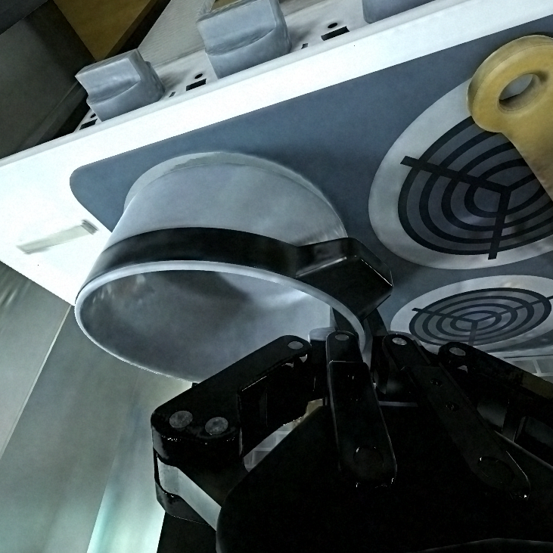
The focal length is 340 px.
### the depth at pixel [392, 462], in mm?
about 68 mm

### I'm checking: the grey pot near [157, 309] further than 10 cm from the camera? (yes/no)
yes

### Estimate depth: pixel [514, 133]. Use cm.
about 11 cm

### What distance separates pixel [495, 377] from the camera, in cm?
about 10 cm

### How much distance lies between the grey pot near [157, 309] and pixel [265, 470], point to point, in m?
about 0.14 m

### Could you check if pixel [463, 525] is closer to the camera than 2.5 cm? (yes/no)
no

